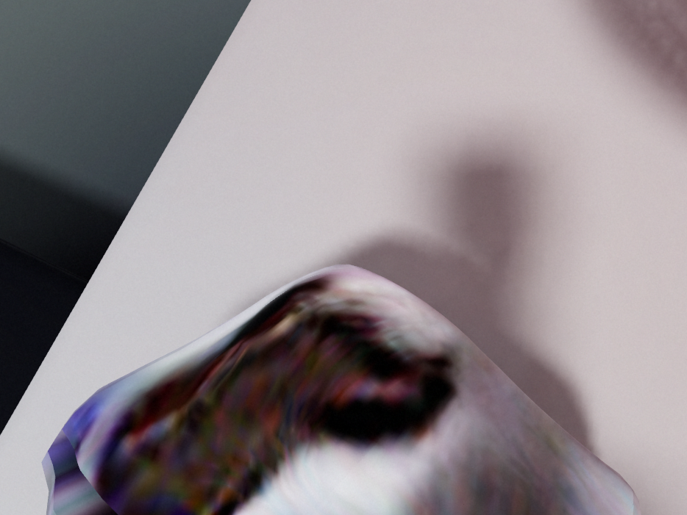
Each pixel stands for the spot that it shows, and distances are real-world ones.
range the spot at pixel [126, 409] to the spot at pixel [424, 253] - 19.0 centimeters.
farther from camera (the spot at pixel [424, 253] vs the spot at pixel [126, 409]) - The spot at pixel [424, 253].
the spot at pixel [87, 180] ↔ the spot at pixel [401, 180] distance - 66.8 centimeters.
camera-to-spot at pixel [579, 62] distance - 37.3 centimeters.
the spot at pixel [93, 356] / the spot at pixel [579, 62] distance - 25.6 centimeters.
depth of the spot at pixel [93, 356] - 37.8 centimeters.
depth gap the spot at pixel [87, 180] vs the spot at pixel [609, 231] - 61.4 centimeters.
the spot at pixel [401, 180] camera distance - 37.3 centimeters.
